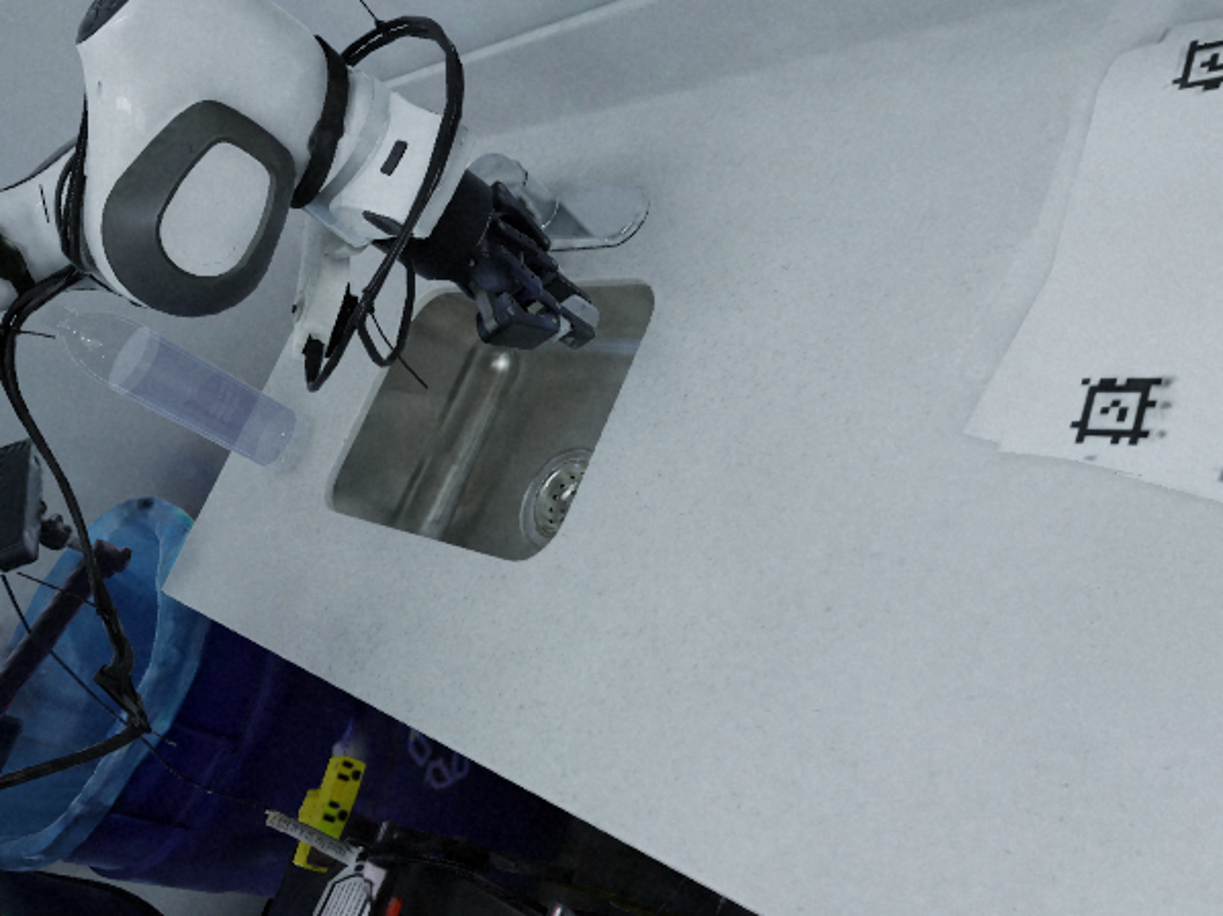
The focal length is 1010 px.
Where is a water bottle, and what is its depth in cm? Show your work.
Location: (127, 371)
Opposite edges: (45, 313), (304, 449)
Span in pixels = sqrt((304 - 45)^2 + (449 - 313)^2) = 293 px
True span ≈ 28.4 cm
Depth = focal length * true span / span in pixels = 1010 * 28.4 / 293 = 97.9 cm
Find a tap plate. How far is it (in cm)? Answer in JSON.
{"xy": [585, 219], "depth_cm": 91.8}
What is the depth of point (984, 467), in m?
0.570
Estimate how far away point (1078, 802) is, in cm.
46.7
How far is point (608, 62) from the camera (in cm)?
93.5
